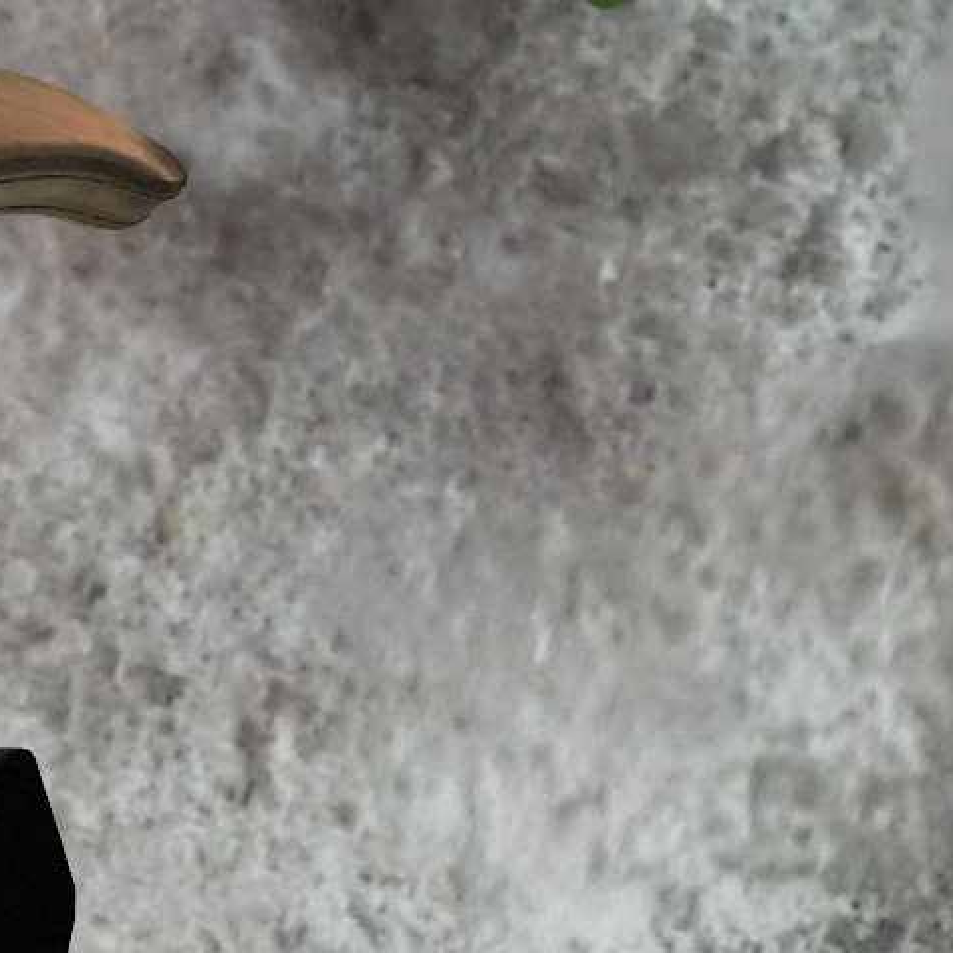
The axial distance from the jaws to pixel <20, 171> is 38.5cm.
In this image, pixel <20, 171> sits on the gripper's left.
